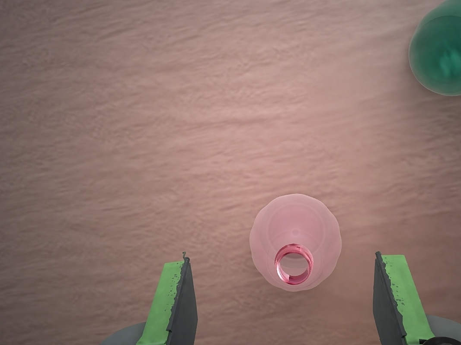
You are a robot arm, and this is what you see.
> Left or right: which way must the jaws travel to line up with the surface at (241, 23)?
left
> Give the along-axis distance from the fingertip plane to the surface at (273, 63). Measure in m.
Approx. 0.340 meters.
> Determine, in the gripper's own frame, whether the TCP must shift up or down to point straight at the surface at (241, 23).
You'd move up.
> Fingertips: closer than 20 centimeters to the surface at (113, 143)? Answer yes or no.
no
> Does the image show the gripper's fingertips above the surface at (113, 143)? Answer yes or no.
No.
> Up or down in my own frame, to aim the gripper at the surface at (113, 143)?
Go down.
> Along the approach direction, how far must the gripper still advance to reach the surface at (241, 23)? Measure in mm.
Looks like 355 millimeters.
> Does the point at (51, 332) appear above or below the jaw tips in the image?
The point at (51, 332) appears below the jaw tips in the image.
